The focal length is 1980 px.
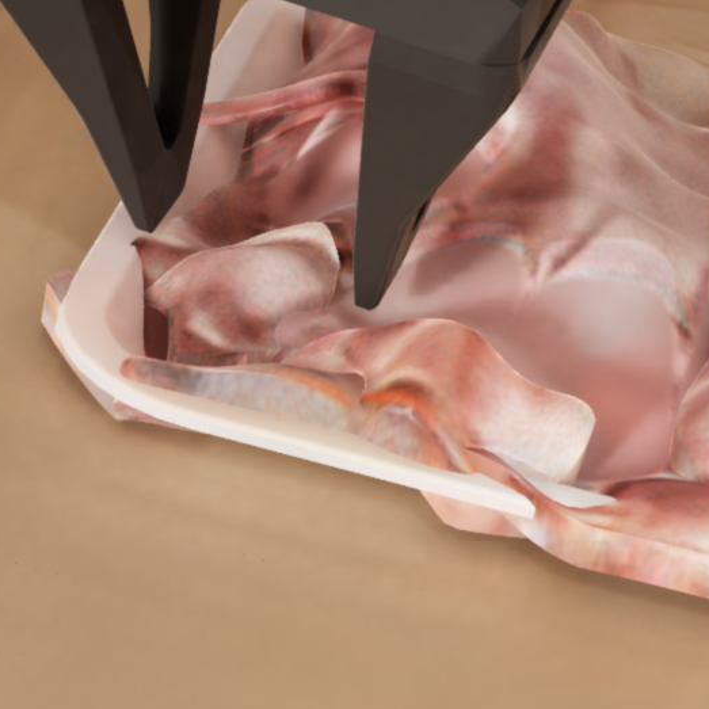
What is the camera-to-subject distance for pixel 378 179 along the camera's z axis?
0.951 feet

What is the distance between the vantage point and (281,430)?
30.6 cm

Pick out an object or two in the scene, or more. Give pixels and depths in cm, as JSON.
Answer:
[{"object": "white tray", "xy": [99, 302], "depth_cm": 32.7}]

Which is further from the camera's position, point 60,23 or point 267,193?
point 267,193

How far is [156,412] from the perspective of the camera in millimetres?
306

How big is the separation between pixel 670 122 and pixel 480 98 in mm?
168

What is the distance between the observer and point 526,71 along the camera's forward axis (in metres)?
0.26

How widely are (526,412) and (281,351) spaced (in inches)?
1.73

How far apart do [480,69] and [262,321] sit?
8.6 cm

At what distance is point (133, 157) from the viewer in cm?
31.6

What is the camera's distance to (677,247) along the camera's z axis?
0.36 m

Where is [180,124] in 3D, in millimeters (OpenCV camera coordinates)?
(-29, -39, 333)

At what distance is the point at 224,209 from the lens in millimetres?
372

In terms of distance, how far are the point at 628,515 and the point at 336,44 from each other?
159 millimetres

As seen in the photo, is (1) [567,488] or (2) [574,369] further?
(2) [574,369]

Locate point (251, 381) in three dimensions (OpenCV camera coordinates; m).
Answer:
(-0.016, 0.004, 0.306)

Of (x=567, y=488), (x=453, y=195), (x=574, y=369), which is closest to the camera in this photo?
(x=567, y=488)

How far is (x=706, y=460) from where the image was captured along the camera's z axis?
1.044 feet
